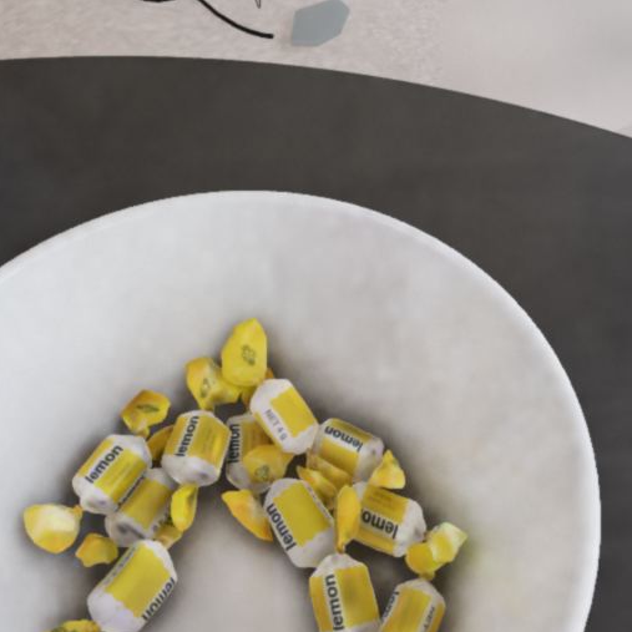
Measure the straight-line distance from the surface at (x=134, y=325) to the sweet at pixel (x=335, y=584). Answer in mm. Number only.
94
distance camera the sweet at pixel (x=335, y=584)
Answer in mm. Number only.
190
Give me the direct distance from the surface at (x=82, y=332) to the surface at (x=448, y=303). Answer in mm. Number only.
103
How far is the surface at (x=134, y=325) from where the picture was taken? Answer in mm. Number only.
220
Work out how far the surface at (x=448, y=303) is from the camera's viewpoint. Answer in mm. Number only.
192
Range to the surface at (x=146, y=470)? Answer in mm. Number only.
218
